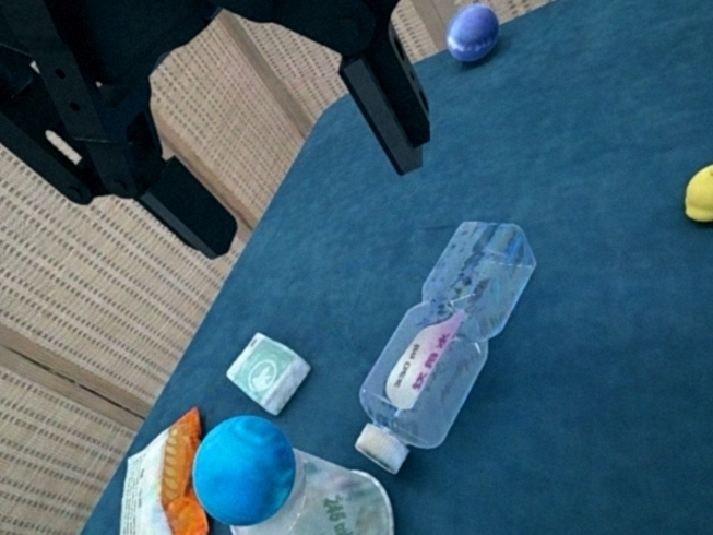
### is the blue ball @ (262, 475) behind the shiny purple-blue ball @ (470, 22) depth-wise
a. Yes b. No
b

### Could you estimate how far the surface at (710, 488) is from the camera?
a. 15.8 inches b. 5.7 inches c. 11.3 inches d. 8.1 inches
d

### Is the clear water bottle @ (455, 330) at less than 20 inches from the camera?
a. No b. Yes
b

### Depth-wise, the surface at (622, 260) or the surface at (361, 242): which comes first?
a. the surface at (622, 260) b. the surface at (361, 242)
a

### Which lies at the greater depth: the surface at (88, 1) or the surface at (213, 42)?
a. the surface at (88, 1) b. the surface at (213, 42)
b

### Would you say the surface at (491, 59) sits under 50 inches away from the camera?
a. No b. Yes
b

### I want to know how far the surface at (38, 523) is from the camera.
a. 31.0 inches b. 55.0 inches c. 97.6 inches d. 173.3 inches
a

